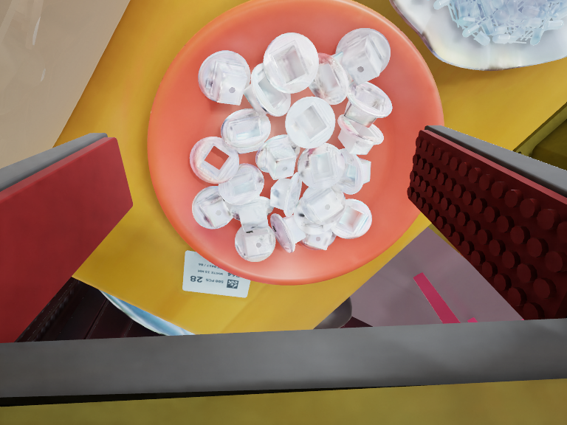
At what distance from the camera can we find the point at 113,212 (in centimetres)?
8.6

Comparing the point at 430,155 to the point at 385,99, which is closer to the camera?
the point at 430,155

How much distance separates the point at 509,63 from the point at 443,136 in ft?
0.568

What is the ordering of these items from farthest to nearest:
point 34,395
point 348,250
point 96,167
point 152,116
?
point 348,250, point 152,116, point 96,167, point 34,395

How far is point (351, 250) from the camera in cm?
26.4

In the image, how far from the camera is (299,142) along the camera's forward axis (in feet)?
0.705

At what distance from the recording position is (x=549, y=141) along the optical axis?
46.4 cm

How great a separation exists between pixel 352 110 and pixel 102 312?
520 mm

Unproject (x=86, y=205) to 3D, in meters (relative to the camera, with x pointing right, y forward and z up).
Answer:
(-0.045, 0.073, 0.002)

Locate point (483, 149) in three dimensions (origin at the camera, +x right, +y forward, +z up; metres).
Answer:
(0.043, 0.069, 0.014)

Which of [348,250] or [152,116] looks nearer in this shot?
[152,116]

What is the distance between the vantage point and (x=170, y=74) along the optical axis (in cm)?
18.5

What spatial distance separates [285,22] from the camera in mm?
184

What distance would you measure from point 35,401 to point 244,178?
0.714 feet

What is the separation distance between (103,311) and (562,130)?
29.65 inches

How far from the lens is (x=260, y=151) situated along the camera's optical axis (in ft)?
0.707

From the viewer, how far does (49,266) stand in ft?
0.199

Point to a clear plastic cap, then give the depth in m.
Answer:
(362,50), 0.183 m
